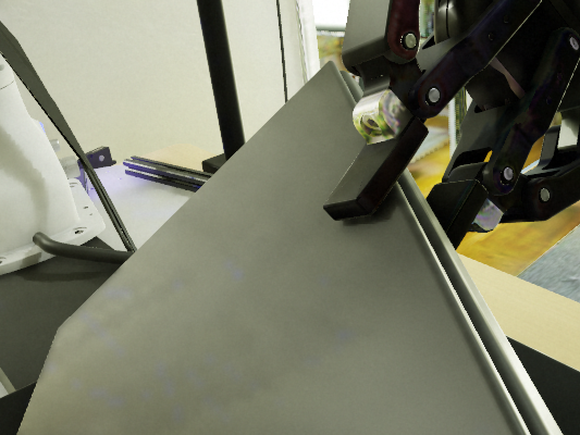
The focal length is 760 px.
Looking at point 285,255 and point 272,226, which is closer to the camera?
point 285,255

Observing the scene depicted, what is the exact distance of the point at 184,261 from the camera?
0.35m

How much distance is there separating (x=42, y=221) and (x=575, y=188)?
560 millimetres

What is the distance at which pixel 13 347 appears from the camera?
0.58 meters

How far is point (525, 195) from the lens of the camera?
0.864ft

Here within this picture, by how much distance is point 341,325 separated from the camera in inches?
8.05

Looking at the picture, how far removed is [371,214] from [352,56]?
56 mm

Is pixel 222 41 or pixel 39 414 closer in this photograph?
pixel 39 414

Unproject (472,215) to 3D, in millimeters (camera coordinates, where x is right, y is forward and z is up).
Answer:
(60, 251, 1)

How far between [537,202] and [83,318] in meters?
0.27

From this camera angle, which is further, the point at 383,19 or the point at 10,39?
the point at 10,39

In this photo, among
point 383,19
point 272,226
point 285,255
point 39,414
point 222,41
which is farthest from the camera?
point 222,41

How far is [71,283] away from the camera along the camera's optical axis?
2.174 feet

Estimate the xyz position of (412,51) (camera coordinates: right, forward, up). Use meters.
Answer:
(0.039, 0.239, 0.052)

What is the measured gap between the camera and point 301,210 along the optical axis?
283mm

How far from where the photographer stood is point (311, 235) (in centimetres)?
26.0

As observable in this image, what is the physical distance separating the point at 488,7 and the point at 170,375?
169 mm

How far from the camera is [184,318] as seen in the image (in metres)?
0.30

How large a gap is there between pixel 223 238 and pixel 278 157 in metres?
0.05

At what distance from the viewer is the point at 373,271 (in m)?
0.21

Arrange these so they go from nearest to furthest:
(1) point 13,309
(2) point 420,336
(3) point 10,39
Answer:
(2) point 420,336 → (1) point 13,309 → (3) point 10,39

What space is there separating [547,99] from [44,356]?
430 mm

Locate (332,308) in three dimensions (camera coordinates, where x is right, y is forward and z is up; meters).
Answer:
(0.012, 0.215, -0.026)
